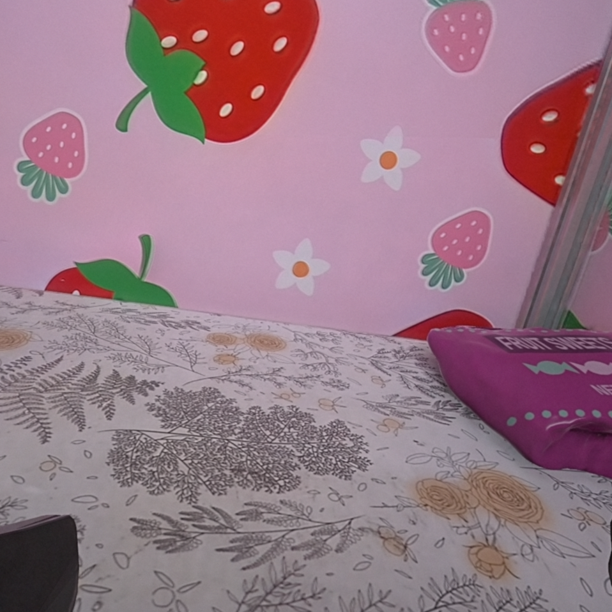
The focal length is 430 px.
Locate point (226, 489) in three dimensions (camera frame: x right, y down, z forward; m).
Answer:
(-0.042, 0.094, 0.225)

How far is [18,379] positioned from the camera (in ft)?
0.906

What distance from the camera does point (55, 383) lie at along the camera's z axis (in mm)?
280

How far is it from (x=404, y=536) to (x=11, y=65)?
0.517 meters

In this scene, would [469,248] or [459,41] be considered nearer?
[459,41]

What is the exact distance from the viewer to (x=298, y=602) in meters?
0.177

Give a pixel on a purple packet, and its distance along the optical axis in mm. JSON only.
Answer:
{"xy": [547, 393], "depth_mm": 309}

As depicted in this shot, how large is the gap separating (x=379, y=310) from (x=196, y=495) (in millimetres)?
339

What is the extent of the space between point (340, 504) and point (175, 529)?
0.278 ft

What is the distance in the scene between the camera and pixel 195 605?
167 millimetres

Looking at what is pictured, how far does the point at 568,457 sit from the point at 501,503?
0.256 feet

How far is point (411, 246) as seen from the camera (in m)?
0.491

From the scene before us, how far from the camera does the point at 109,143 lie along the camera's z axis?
426mm

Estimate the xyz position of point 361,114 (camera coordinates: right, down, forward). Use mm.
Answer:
(56, -198, 440)

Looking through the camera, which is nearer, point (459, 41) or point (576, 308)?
point (459, 41)

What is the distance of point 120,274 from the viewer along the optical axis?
0.470 metres

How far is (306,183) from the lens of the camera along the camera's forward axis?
458 mm

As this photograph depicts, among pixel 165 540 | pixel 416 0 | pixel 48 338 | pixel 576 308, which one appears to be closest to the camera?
pixel 165 540
